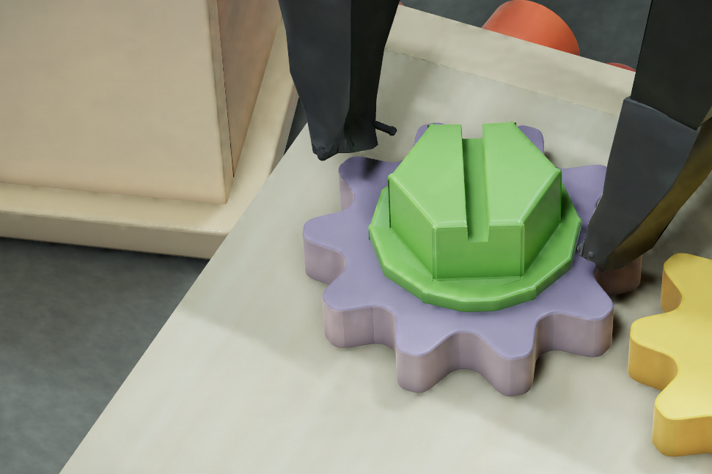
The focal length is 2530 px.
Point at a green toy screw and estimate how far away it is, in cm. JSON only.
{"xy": [489, 251], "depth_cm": 39.1}
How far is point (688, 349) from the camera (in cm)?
38.7
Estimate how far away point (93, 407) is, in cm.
56.0
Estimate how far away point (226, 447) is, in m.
0.386
